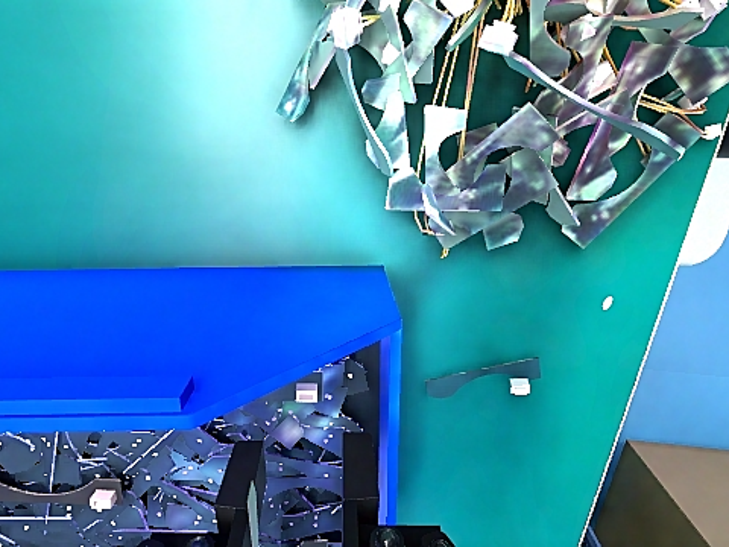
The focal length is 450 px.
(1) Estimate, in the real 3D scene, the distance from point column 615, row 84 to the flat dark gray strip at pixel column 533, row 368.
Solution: 10.9 cm
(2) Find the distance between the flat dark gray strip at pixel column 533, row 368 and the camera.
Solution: 18.8 cm
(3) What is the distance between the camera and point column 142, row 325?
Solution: 11.6 cm
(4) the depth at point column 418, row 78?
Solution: 13.6 cm
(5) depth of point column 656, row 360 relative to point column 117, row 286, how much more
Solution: 100.3 cm
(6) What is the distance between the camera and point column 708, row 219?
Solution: 77.7 cm
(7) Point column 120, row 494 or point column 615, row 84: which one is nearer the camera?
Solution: Point column 615, row 84
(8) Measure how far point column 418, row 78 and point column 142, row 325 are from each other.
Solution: 10.7 cm
